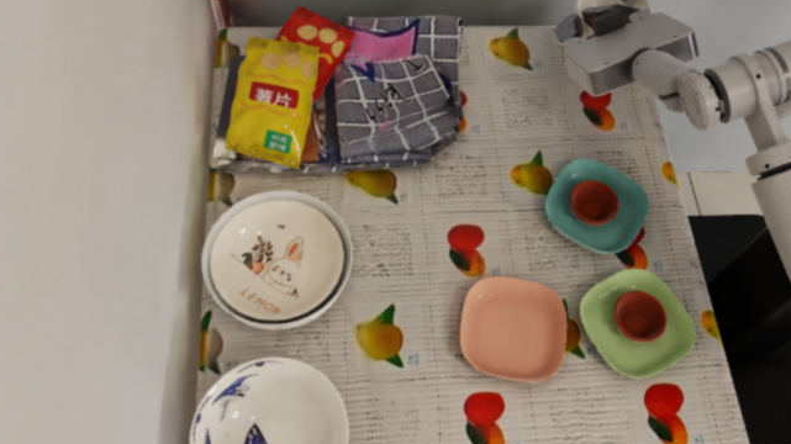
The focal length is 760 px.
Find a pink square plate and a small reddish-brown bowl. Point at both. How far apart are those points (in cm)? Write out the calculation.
Pink square plate: at (504, 321), depth ≈ 106.4 cm
Small reddish-brown bowl: at (650, 322), depth ≈ 107.0 cm
Gap across the image ≈ 20.8 cm
Depth gap = 107.0 − 106.4 = 0.6 cm
Distance = √(gap across the image² + depth gap²) = √(20.8² + 0.6²) = 20.8 cm
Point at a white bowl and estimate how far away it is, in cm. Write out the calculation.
Position in the image: (264, 275)
Edges: (209, 260), (342, 260)
Apparent size = 342 − 209 = 133 px
Actual size ≈ 18.0 cm
Depth = focal length × actual size ÷ apparent size = 760 × 18.0 ÷ 133 = 102.9 cm
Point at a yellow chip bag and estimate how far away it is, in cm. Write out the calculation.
Position in the image: (268, 128)
Edges: (262, 158), (284, 42)
Apparent size = √((284 − 262)² + (158 − 42)²) = 118 px
Actual size ≈ 18.1 cm
Depth = focal length × actual size ÷ apparent size = 760 × 18.1 ÷ 118 = 116.6 cm
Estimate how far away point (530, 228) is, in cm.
114.5
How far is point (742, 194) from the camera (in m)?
2.088
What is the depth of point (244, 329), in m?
1.035
